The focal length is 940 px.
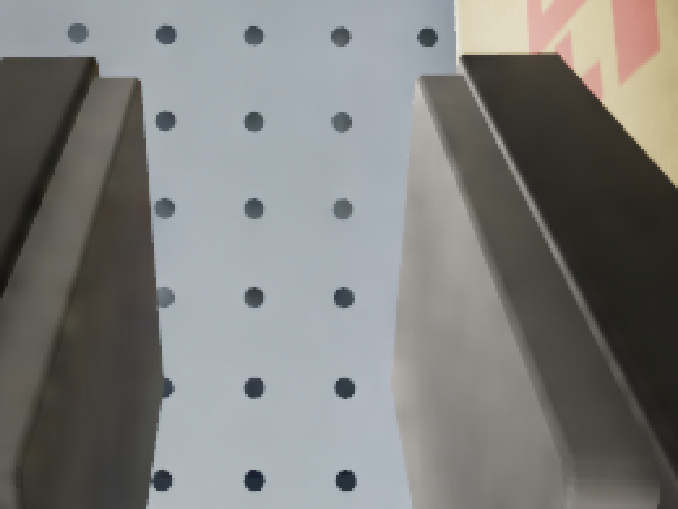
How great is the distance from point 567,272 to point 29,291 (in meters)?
0.023

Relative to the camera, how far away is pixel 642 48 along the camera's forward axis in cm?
12.7

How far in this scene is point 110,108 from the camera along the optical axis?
0.182ft

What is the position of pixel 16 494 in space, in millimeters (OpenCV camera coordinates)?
(-11, 8, 31)

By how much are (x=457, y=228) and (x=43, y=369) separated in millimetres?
23

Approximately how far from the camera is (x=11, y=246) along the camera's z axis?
4.1 cm

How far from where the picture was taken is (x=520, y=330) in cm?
3.8

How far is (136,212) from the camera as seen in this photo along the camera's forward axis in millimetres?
59

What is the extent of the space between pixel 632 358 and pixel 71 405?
0.073 ft

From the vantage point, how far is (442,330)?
5.4cm

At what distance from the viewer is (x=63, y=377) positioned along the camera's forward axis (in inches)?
1.47

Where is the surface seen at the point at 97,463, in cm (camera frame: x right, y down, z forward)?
(-1.2, 1.0, 4.5)

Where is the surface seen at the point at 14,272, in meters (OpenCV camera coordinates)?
(-0.014, 0.001, 0.040)

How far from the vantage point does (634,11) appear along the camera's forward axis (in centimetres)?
13.0

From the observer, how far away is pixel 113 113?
0.055 metres
